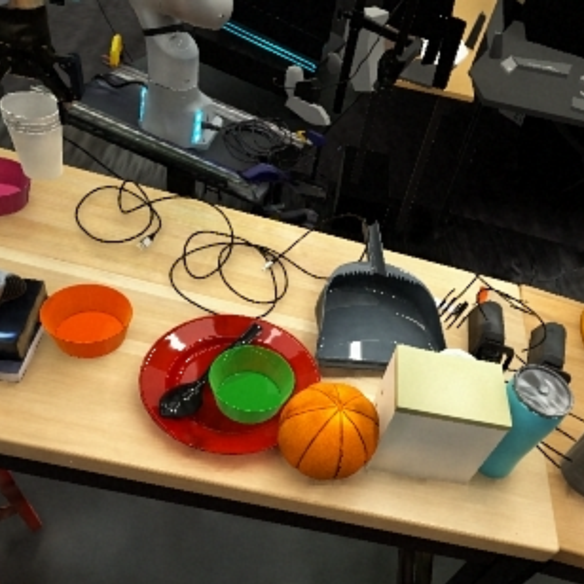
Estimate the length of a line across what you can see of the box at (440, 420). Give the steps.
True size: about 18.7 cm
Opposite edges: (431, 479), (451, 354)
Size in the image = sqrt((451 - 431)^2 + (479 - 354)^2) = 127 px
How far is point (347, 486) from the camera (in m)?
0.784
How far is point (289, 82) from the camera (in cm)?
163.0
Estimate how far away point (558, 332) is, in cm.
104.7
